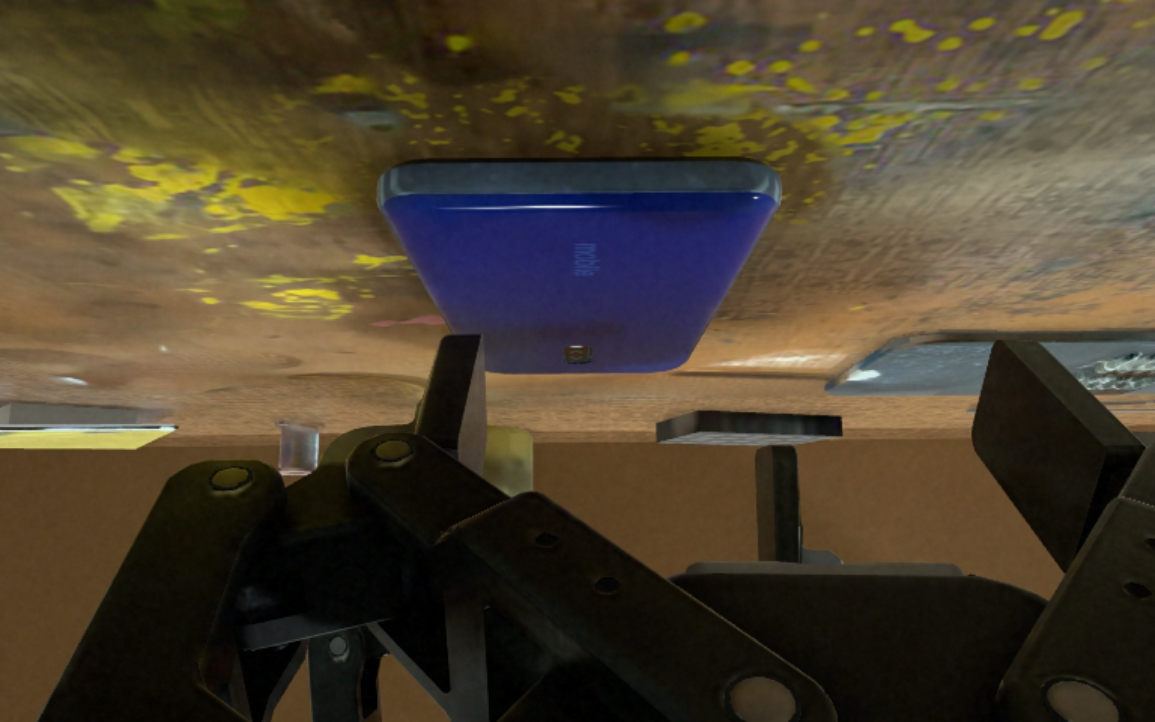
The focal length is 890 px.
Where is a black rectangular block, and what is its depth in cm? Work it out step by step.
Location: (785, 432)
Edge pixels: (655, 427), (841, 427)
Size in pixels = 841 - 655 = 186 px
Real size: about 10.6 cm
Depth = focal length * real size / size in pixels = 890 * 10.6 / 186 = 50.7 cm
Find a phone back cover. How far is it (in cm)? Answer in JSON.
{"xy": [612, 263], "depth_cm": 20.1}
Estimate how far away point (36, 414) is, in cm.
44.6
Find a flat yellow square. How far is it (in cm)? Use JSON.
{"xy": [93, 430], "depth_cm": 45.2}
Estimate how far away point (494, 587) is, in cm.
8.6
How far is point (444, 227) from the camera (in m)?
0.178
